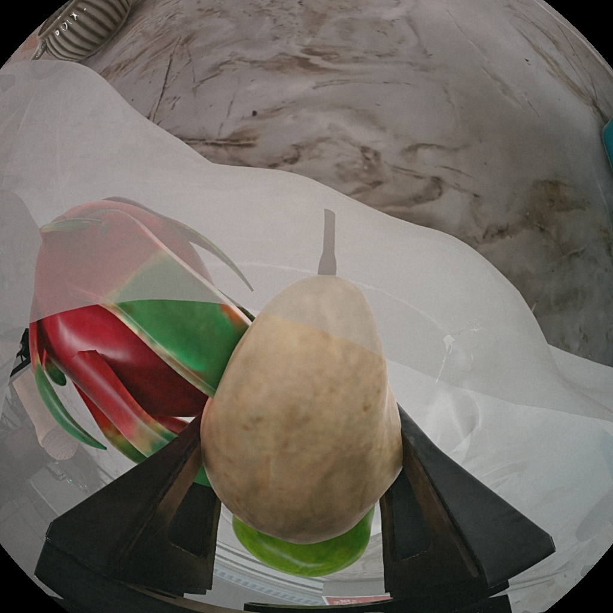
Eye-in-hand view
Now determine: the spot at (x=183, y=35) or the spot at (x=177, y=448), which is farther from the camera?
the spot at (x=183, y=35)

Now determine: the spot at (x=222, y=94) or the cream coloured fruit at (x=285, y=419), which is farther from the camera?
the spot at (x=222, y=94)

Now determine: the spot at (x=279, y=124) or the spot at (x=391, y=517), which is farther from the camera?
the spot at (x=279, y=124)

